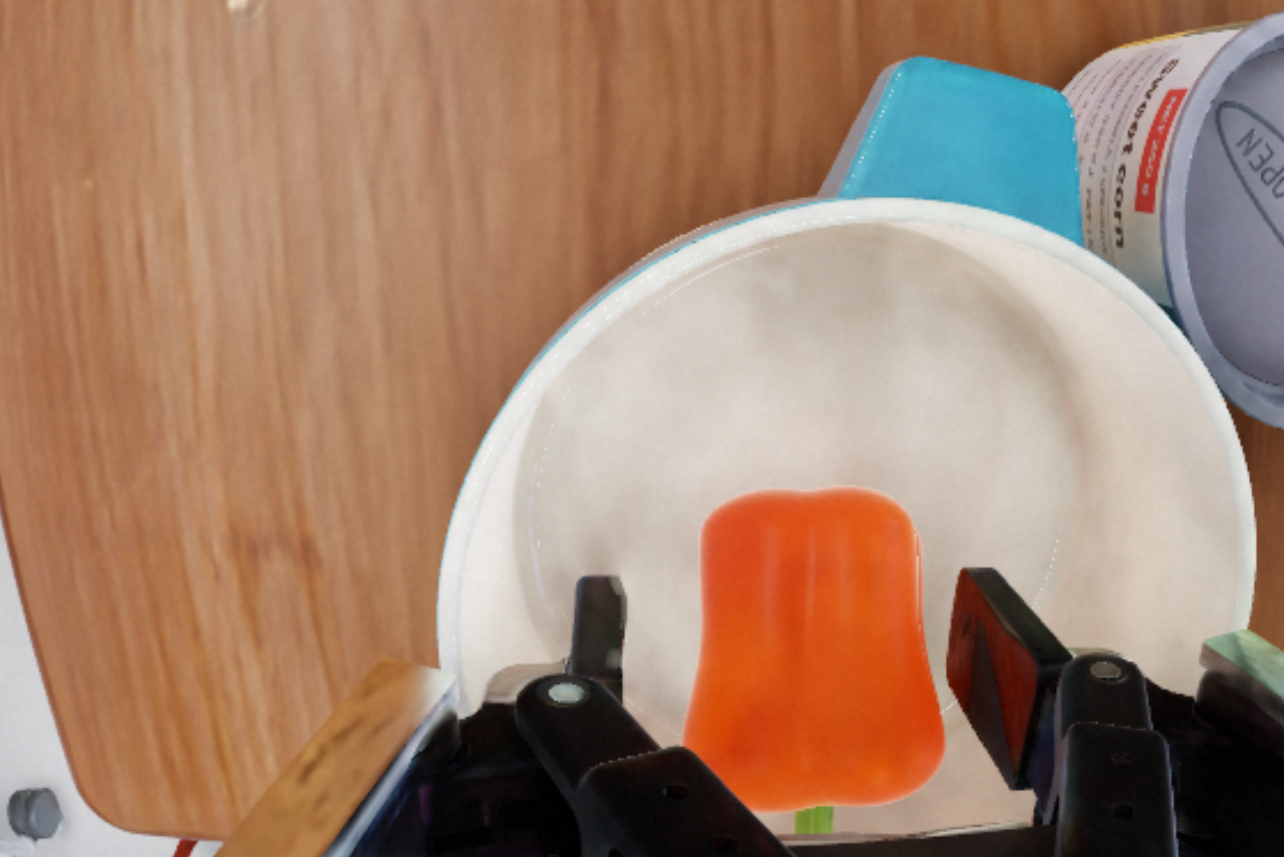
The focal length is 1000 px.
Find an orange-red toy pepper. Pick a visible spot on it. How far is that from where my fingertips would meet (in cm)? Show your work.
Where the fingertips would meet: at (788, 616), depth ≈ 17.0 cm
Orange-red toy pepper: at (809, 637), depth ≈ 15.3 cm
Forward = object depth - fingertip depth = 15.3 - 17.0 = -1.7 cm
Right of the fingertips ≈ 0.0 cm
Down from the fingertips ≈ 0.0 cm
Distance = √(forward² + right² + down²) = √((-1.7)² + 0.0² + 0.0²) = 1.7 cm
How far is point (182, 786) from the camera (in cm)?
21.8
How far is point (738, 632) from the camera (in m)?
0.157
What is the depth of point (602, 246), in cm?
18.1
